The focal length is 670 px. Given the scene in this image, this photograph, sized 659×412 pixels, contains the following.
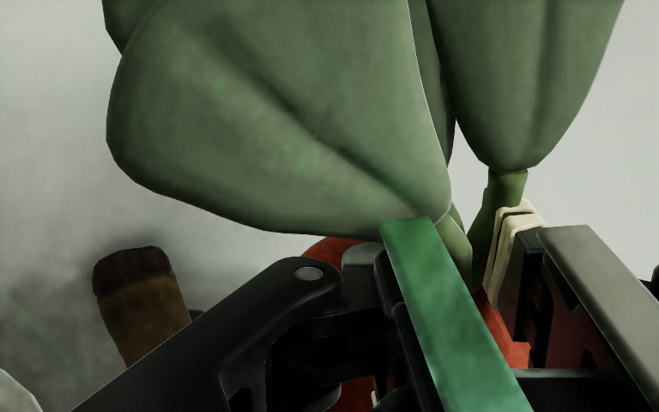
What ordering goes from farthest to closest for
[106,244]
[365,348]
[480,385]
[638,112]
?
[638,112], [106,244], [365,348], [480,385]

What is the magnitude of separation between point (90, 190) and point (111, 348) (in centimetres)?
8.3

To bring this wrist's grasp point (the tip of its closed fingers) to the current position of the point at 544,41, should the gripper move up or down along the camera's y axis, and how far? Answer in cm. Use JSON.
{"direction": "up", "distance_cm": 3.6}

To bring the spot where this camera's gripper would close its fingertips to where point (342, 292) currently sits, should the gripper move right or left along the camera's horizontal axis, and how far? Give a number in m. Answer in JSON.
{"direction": "left", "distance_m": 0.028}

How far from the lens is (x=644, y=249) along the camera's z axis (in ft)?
1.04

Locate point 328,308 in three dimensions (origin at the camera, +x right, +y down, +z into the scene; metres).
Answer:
(0.000, 0.018, 0.119)

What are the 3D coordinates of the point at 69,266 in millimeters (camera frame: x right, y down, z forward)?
(-92, 21, 237)

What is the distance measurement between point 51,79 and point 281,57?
11.6cm

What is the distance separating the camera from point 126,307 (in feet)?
0.73

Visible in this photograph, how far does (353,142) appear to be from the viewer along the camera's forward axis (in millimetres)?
112

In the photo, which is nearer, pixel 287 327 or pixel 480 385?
pixel 480 385

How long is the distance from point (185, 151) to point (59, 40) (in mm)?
101

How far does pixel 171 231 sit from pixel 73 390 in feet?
0.32

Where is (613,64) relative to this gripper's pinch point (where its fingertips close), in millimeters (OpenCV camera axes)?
(71, -55, 66)

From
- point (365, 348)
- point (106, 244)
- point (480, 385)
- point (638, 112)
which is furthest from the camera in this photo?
point (638, 112)

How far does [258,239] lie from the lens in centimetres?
25.2

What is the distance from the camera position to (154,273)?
0.23 meters

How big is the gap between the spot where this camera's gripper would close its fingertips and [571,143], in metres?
0.11

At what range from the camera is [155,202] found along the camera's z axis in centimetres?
22.8

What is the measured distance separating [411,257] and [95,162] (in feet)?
0.45

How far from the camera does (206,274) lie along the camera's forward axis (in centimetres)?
25.7

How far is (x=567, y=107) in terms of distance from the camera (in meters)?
0.14

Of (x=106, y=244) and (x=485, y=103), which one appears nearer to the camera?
(x=485, y=103)

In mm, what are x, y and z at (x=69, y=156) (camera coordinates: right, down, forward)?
(-81, -15, 208)

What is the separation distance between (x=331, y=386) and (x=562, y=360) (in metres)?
0.04

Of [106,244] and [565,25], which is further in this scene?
[106,244]

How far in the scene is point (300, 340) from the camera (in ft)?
0.40
